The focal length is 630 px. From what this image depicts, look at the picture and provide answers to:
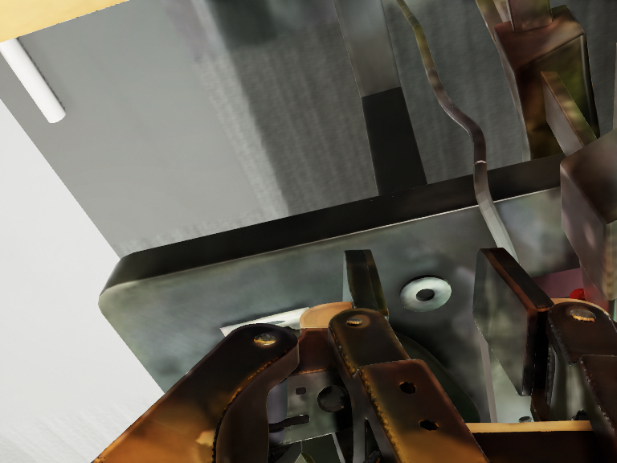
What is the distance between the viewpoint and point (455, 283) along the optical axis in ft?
0.82

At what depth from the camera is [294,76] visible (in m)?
1.14

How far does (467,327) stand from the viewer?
27.0 centimetres

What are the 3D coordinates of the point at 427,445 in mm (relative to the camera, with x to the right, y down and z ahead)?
(16, 29, 85)

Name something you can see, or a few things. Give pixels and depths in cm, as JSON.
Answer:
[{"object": "washer", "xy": [418, 284], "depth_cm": 24.6}]

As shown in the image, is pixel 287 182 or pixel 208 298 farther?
pixel 287 182

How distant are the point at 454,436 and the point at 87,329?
165.1cm

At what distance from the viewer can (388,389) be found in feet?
0.32

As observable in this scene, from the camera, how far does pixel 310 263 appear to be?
23.9 centimetres

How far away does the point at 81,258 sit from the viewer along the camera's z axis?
1435 mm

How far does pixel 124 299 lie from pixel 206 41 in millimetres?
909

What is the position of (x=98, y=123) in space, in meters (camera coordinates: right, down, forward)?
(-0.393, -0.202, 1.188)

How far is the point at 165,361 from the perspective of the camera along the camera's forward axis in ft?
0.92

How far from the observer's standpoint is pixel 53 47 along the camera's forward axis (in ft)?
3.54

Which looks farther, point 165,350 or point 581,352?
point 165,350

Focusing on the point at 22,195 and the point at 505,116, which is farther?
the point at 22,195

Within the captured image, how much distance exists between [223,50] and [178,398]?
105.5 cm

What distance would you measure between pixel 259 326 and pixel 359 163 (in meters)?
1.17
